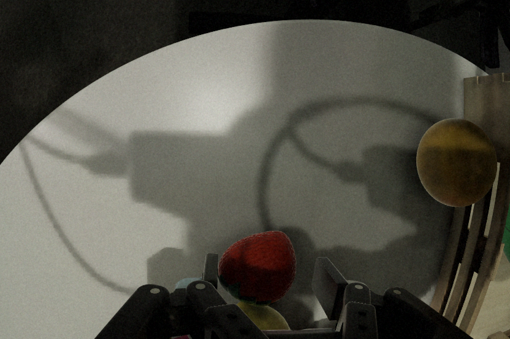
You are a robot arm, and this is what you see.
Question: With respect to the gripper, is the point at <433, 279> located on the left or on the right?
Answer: Right

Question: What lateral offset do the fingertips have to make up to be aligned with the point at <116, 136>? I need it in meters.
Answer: Left 0.091 m

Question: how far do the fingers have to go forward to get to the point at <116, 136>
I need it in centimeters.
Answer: 2.2 cm

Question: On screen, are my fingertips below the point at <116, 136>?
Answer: Yes

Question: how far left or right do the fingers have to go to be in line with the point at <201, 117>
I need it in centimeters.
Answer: Left 3.8 cm

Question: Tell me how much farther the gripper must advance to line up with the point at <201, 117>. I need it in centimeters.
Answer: 2.4 cm

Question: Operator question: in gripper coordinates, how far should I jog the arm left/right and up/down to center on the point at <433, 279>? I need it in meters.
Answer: Right 0.160 m, down 0.036 m

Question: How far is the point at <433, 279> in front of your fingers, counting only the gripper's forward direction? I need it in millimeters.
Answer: 28 mm

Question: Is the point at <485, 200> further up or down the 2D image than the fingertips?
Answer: Up

